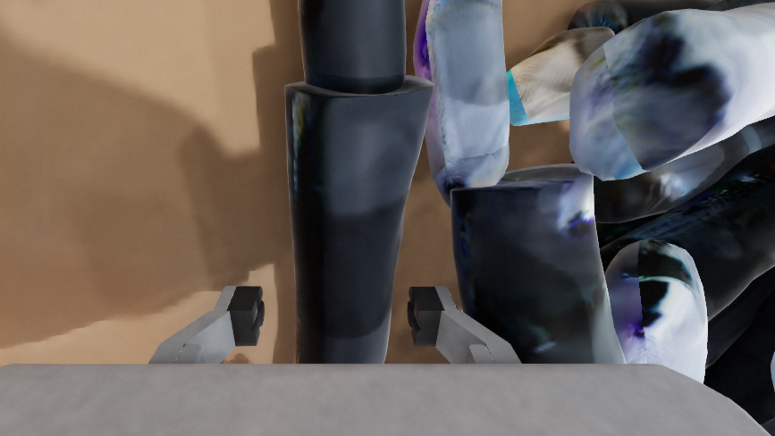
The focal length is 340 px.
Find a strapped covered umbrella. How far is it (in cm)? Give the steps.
Location: (349, 215)
Endpoints: (287, 158), (418, 158)
Apparent size = 418 - 287 = 131 px
Physical size: about 4.3 cm
Distance from the camera = focal length * physical size / apparent size = 340 * 4.3 / 131 = 11.2 cm
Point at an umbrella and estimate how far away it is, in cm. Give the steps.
Location: (677, 64)
Endpoints: (665, 11), (712, 144)
Apparent size = sqrt((712 - 665)^2 + (144 - 11)^2) = 141 px
Physical size: about 3.2 cm
Distance from the camera = focal length * physical size / apparent size = 340 * 3.2 / 141 = 7.7 cm
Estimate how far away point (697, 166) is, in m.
0.19
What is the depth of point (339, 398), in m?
0.08
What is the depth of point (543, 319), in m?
0.11
